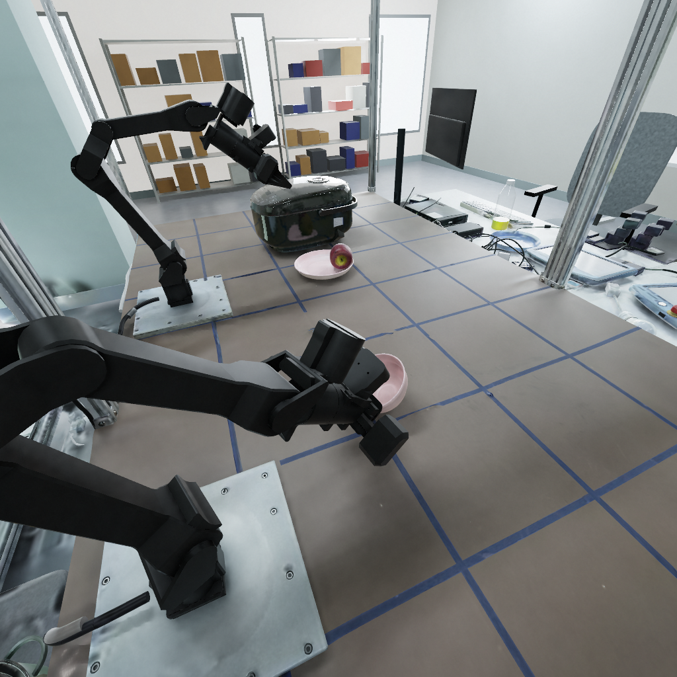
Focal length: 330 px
farther target (the kitchen appliance near (279, 213), the spot at pixel (611, 147)): The kitchen appliance near (279, 213)
farther target (the spot at pixel (67, 377), the dark red apple near (341, 252)): The dark red apple near (341, 252)
farther target (the teach pendant near (596, 266), the clear bottle near (506, 210)): The clear bottle
